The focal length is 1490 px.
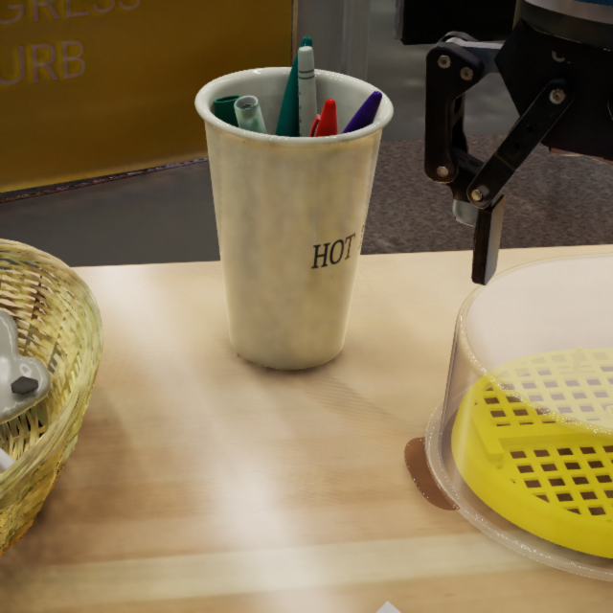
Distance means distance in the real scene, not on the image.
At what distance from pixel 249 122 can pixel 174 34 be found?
919 mm

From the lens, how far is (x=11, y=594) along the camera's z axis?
0.59m

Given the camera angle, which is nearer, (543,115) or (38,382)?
(543,115)

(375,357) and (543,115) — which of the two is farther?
(375,357)

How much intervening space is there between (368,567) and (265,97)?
0.817 feet

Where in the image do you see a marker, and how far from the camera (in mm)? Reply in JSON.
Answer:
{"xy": [306, 124], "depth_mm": 725}

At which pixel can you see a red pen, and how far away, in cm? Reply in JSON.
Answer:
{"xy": [328, 113], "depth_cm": 66.4}

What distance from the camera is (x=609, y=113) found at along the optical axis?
1.978 feet

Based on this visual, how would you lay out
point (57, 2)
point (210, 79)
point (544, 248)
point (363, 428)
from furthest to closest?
point (210, 79)
point (57, 2)
point (544, 248)
point (363, 428)

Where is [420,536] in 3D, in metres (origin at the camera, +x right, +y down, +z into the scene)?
(0.048, 0.098, 0.634)

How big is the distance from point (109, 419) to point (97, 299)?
11.5 cm

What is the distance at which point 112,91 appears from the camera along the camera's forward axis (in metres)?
1.56

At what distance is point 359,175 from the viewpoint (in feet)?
2.27

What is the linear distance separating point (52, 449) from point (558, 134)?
0.24m

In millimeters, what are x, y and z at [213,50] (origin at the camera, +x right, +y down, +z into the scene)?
(-99, -272, 1585)

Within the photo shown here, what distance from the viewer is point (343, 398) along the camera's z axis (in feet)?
2.38

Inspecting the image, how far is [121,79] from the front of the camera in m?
1.56

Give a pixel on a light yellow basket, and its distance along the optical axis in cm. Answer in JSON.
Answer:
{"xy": [21, 488], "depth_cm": 56.4}

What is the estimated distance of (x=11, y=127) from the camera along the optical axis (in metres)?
1.53

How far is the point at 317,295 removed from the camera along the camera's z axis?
2.360ft
